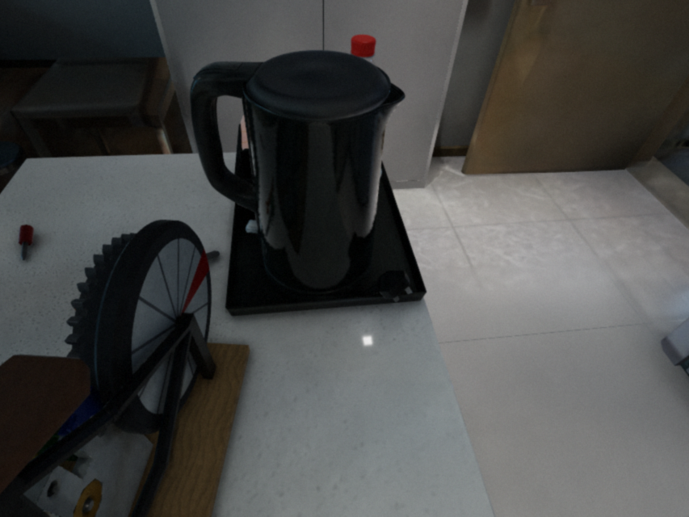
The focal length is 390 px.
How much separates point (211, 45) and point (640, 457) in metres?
1.99

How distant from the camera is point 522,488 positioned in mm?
1120

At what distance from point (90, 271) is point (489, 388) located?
51.68 inches

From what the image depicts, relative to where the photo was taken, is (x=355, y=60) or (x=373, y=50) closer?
(x=355, y=60)

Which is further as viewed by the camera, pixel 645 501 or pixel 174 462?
pixel 645 501

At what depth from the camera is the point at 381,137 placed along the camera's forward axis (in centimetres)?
36.7

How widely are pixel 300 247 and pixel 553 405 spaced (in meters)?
1.25

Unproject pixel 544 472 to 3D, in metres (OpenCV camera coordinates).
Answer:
(0.589, 0.631, 1.151)

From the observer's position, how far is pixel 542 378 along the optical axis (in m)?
1.35

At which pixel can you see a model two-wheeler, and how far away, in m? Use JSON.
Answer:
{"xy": [151, 289], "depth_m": 0.288}

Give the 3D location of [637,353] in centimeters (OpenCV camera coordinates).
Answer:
(108.3, 35.1, 143.8)

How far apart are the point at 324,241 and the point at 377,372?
15.4 centimetres

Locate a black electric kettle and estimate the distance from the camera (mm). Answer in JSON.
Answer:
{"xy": [318, 154], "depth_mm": 334}

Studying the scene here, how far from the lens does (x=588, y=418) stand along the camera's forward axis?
4.155ft

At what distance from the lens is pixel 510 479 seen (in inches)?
44.66

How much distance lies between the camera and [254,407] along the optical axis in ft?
1.30

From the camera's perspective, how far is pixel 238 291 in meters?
0.49

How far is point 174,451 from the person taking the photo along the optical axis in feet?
1.16

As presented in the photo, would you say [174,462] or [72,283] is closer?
[174,462]
